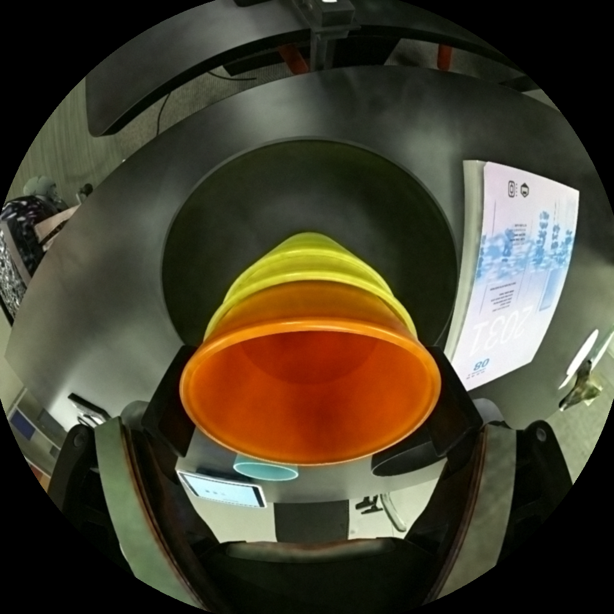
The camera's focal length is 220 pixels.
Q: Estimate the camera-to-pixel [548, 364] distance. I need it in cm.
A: 26.6
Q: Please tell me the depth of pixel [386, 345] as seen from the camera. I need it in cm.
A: 8.6
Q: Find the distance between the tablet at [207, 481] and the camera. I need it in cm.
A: 44.8
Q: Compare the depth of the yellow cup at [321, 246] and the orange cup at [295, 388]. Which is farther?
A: orange cup
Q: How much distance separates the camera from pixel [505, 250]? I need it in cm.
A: 13.2
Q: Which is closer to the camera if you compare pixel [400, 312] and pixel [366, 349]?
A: pixel [400, 312]
